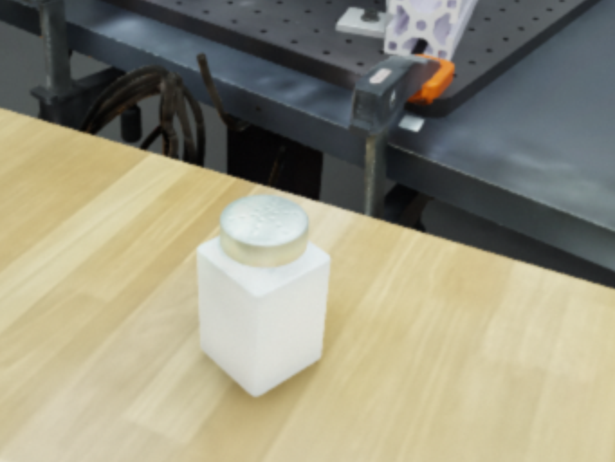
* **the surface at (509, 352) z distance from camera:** 31.0cm
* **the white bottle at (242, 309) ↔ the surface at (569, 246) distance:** 20.0cm
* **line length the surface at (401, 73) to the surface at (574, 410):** 19.2cm
